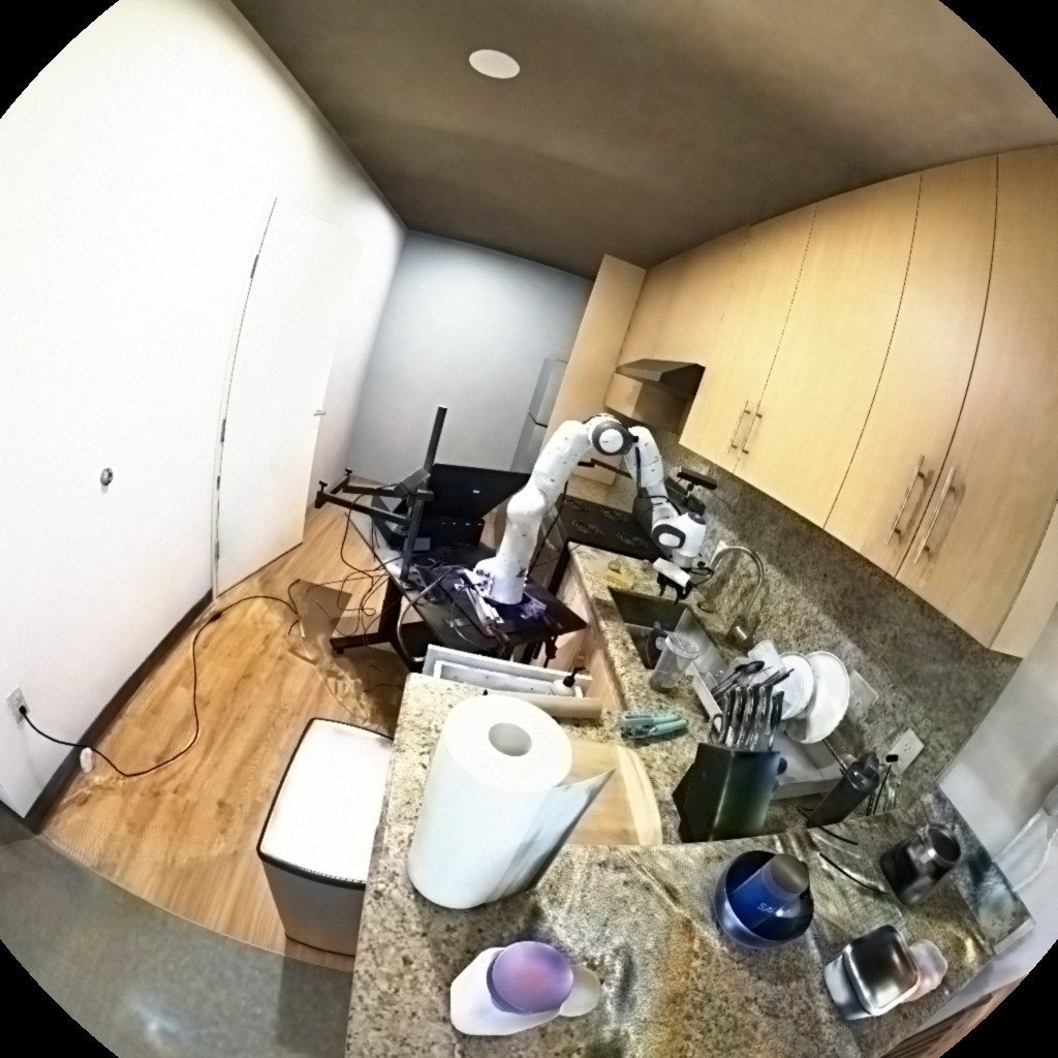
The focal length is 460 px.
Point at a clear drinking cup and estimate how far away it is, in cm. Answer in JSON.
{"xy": [678, 662], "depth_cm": 114.5}
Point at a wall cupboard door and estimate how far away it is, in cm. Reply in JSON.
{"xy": [846, 307], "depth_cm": 99.5}
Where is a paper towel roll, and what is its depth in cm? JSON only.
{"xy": [492, 792], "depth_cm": 33.3}
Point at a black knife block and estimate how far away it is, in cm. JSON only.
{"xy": [718, 797], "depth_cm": 68.1}
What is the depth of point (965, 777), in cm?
60.0
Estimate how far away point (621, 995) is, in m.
0.344
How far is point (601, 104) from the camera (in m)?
1.073
